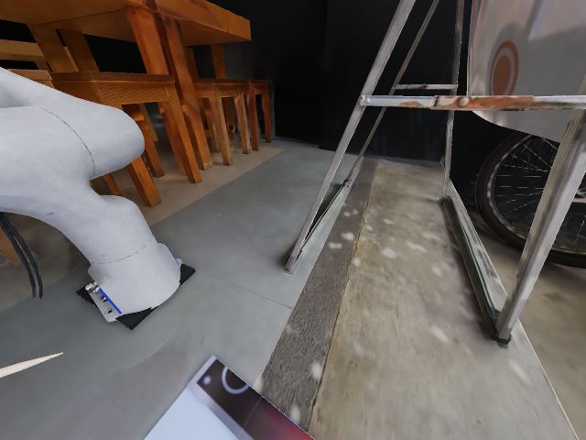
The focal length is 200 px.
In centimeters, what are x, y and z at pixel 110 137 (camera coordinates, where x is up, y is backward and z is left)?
(13.4, -31.9, 29.6)

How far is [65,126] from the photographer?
272mm

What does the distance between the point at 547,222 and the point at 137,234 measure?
2.077 ft

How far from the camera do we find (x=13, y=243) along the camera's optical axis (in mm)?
292

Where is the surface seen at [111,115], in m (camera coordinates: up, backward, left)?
(0.174, -0.330, 0.304)

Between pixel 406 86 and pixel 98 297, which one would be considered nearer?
pixel 98 297

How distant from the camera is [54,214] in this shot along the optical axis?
0.282 meters

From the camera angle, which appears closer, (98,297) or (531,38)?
(531,38)

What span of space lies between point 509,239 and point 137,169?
1693mm

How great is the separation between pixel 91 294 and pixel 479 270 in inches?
37.23

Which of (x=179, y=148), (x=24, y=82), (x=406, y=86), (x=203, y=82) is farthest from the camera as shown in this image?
(x=203, y=82)

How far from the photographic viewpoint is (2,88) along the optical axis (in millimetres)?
271

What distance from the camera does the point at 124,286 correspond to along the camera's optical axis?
39.7 cm

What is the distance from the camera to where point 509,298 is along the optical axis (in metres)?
0.332

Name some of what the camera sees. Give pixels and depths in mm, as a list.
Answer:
- thin wooden skewer (15, 367): 97 mm
- wooden stool (254, 89): 1329 mm

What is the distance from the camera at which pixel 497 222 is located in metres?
1.013

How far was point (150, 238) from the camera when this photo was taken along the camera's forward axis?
41.7 cm

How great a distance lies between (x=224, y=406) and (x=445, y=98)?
514 mm
